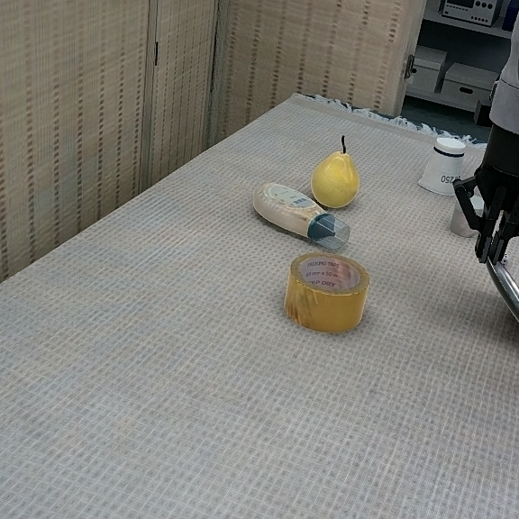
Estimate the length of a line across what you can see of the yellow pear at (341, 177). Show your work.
Real span ≈ 7.0 cm
Edge pixels: (322, 161), (357, 190)
Span in the image = √((357 - 322)² + (190 - 161)²) = 45 px
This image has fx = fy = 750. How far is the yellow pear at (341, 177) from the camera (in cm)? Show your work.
Depth = focal length · real span / span in the image = 750 · 7.0 / 45 = 116.7 cm
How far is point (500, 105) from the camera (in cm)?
80.9
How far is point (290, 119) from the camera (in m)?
1.51
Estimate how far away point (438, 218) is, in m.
1.22
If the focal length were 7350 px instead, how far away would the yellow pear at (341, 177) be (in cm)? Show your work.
Depth = focal length · real span / span in the image = 7350 · 7.0 / 45 = 1143.3 cm
